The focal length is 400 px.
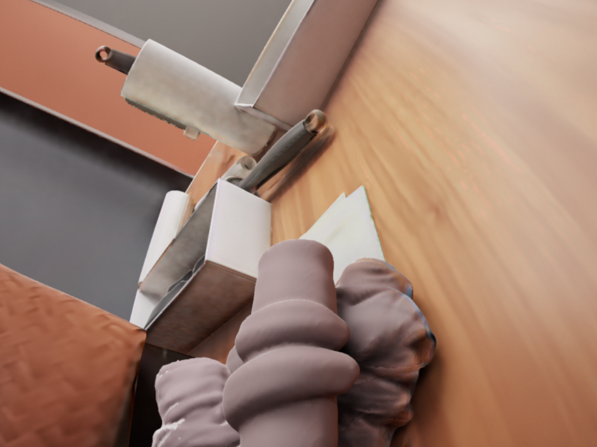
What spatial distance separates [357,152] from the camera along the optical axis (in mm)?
269

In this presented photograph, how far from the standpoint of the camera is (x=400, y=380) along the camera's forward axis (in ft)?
0.46

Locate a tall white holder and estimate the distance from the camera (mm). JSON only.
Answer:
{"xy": [180, 106], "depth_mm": 389}

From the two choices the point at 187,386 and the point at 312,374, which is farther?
the point at 187,386

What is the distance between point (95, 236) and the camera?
0.85m

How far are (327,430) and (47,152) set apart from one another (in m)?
1.10

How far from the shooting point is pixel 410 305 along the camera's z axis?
14.4cm

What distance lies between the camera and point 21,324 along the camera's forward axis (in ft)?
0.58

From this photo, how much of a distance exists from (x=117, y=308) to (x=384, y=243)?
720 mm

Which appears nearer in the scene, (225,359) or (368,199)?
(368,199)

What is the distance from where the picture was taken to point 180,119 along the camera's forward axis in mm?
405

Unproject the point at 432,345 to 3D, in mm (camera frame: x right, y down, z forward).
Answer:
(51, 46, 141)

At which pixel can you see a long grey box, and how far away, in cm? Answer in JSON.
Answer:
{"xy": [291, 71], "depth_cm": 33.0}

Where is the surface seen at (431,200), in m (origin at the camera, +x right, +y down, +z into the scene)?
(0.066, -0.011, 0.191)

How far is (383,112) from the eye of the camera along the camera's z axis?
10.27 inches

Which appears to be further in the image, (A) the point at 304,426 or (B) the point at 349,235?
(B) the point at 349,235

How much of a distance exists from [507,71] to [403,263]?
0.11 meters

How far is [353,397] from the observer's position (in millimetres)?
139

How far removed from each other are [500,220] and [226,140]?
33.6 centimetres

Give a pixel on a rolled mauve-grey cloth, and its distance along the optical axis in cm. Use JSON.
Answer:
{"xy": [289, 307], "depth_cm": 12.0}
